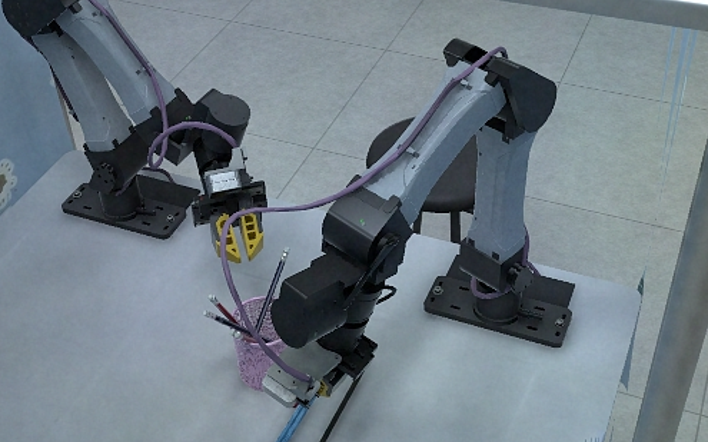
delta depth the surface at <328, 125> vs the surface at <86, 293>?
Answer: The depth of the surface at <328, 125> exceeds that of the surface at <86, 293> by 5.2 feet.
What is the distance between the camera and the surface at <55, 255>?
Answer: The camera sees the surface at <55, 255> at a depth of 5.0 feet.
The surface at <223, 210> — depth?
Answer: In this image, the depth of the surface at <223, 210> is roughly 4.3 feet.
How far off is the surface at <409, 426> from whoever took this picture?
Answer: Relative to the camera, the surface at <409, 426> sits at a depth of 4.1 feet.
Find the distance between the surface at <77, 97> and the camera.
Answer: The camera sees the surface at <77, 97> at a depth of 4.7 feet.
How far away from the viewer does the surface at <153, 354> sit?
Answer: The picture puts the surface at <153, 354> at a depth of 4.5 feet.
